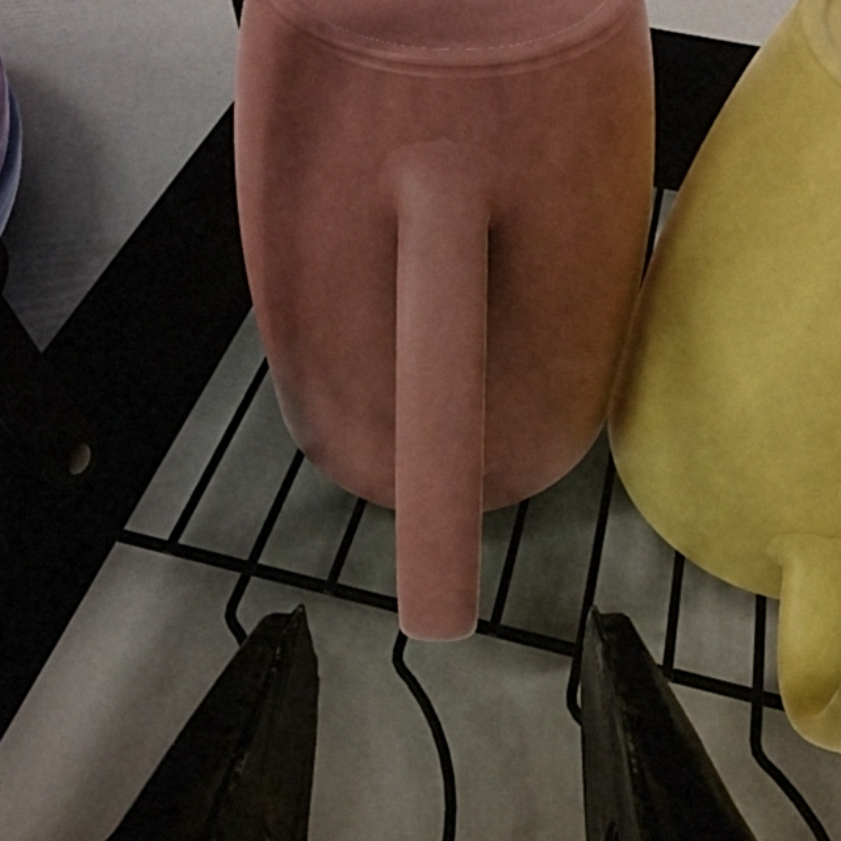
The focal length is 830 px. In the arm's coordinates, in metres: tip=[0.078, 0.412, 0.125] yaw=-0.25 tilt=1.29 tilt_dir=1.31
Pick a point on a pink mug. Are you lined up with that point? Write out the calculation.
Pink mug: pixel (486, 50)
Where the gripper would land if lowered vertically: (448, 768)
Gap right in the image ~ 0.002 m
Gap up in the image ~ 0.065 m
Image right, in the arm's axes = (cos(yaw), sin(yaw)) = (cos(-0.25), sin(-0.25)) = (0.969, -0.247)
Image up, in the arm's axes = (-sin(yaw), cos(yaw)) = (0.247, 0.969)
Move = gap right * image right + gap up * image up = 0.002 * (0.969, -0.247) + 0.065 * (0.247, 0.969) = (0.018, 0.062) m
Goal = tip + move = (0.078, 0.412) + (0.018, 0.062) = (0.096, 0.474) m
Length of the move = sqrt(0.018**2 + 0.062**2) = 0.065 m
Lined up (within 0.02 m)? 0.065 >= 0.02, so no
